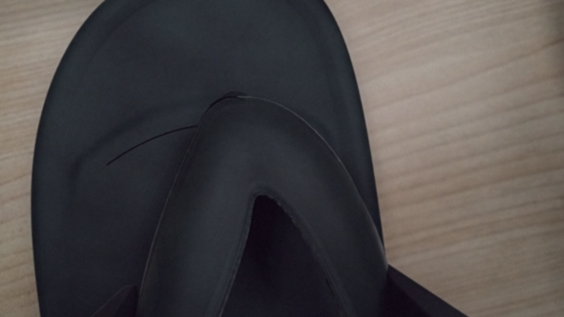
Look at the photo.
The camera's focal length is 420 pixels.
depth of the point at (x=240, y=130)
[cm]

It's 10.0 centimetres away.

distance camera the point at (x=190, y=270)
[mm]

Looks like 90 millimetres.

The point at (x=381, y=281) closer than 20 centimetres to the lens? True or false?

true

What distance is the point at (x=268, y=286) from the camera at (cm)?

It's 13.5 centimetres away.

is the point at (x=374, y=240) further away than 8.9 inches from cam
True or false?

false

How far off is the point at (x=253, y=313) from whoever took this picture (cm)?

Around 13.4 centimetres.

